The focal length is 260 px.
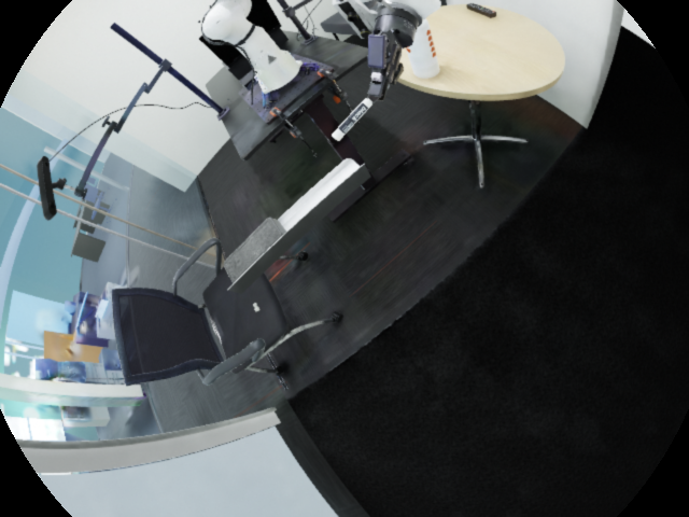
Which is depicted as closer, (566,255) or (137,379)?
(137,379)

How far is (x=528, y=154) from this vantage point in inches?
43.63

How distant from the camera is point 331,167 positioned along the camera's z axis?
1628 mm

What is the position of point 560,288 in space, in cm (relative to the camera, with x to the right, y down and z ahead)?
(100.8, 13.8, 90.9)

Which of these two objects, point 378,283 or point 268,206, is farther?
point 268,206

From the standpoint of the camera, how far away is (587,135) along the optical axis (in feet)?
3.12

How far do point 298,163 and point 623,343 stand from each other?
2.29 m

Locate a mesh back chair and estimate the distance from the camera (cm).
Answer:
(166, 329), 91.7 cm

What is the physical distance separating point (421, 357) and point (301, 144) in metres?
1.64

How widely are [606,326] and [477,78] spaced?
1.23m

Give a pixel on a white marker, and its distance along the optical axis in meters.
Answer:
[353,119], 0.402 meters

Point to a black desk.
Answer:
[251,136]

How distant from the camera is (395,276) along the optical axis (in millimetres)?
1269

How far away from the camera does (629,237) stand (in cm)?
75.7

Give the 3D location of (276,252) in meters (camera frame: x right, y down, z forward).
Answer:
(-0.113, -0.010, 0.416)

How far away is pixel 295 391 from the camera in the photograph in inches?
52.01

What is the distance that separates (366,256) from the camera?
136.1cm

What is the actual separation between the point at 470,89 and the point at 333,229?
3.459 feet

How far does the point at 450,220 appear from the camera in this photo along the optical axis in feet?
4.01

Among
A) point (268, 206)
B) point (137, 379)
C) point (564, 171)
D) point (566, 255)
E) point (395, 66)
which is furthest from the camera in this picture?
point (268, 206)
